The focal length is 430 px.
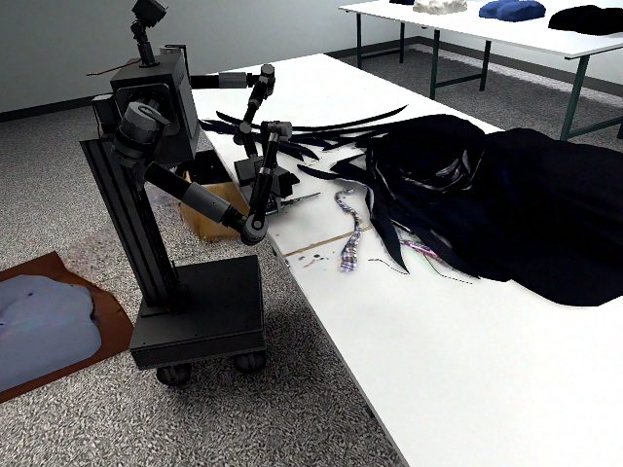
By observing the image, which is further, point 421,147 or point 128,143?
point 421,147

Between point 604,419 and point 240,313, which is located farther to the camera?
point 240,313

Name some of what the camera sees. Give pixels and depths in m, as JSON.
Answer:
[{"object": "dark garment", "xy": [495, 227], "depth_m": 1.317}, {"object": "patterned fabric strip", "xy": [347, 264], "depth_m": 1.253}, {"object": "black pointed strap", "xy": [387, 232], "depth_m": 1.360}]

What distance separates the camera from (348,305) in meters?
1.12

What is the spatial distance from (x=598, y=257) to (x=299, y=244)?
841 mm

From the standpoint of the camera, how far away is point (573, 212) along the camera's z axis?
3.942 ft

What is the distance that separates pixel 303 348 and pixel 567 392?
4.540 feet

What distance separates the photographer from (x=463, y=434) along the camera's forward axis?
81.3cm

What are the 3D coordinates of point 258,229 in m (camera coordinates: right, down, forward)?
(-0.138, -0.011, 1.121)

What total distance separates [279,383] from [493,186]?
124.3cm

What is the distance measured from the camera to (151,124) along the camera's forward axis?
1.07m

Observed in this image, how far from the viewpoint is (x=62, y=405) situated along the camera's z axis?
1957 millimetres

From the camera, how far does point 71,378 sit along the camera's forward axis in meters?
2.08

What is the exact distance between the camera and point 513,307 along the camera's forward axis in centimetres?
106.5

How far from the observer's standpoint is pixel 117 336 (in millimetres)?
2268

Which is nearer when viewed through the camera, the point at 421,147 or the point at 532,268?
the point at 532,268

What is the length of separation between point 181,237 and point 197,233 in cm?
11.9

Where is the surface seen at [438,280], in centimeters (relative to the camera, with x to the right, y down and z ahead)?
(34.5, 12.8, 116.9)
